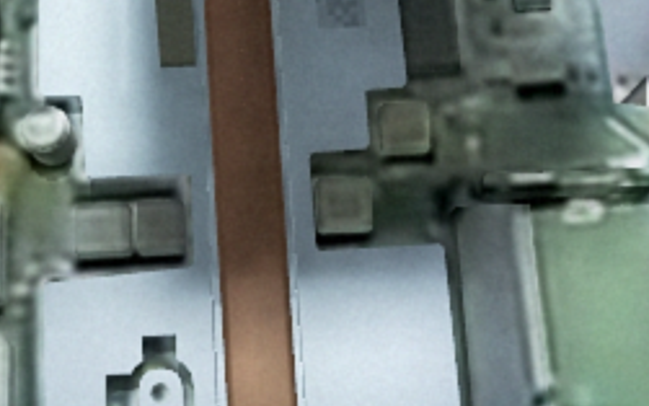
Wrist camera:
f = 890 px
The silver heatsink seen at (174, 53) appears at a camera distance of 11.5 centimetres.
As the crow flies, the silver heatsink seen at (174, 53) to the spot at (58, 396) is 4.6 centimetres.
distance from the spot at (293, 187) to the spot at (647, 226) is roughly 4.5 centimetres
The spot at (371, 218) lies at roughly 11.3 centimetres from the camera.
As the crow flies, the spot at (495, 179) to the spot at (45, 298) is 5.8 centimetres.
